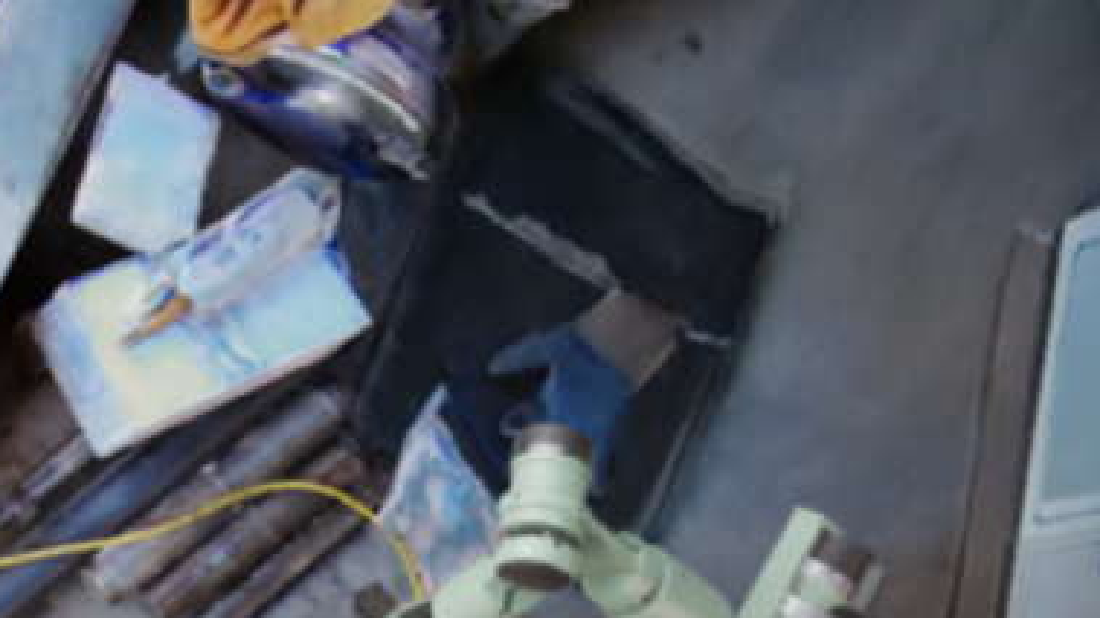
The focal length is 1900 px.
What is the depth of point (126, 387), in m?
1.523
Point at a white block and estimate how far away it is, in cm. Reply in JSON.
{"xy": [256, 332], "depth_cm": 157.6}
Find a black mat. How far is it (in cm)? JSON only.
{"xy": [471, 291], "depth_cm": 182.7}
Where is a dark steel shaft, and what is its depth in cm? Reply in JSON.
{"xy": [256, 535], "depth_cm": 167.9}
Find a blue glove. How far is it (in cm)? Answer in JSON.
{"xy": [637, 329], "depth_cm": 188.1}
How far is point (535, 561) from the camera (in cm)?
124.7
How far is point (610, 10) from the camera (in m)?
1.950
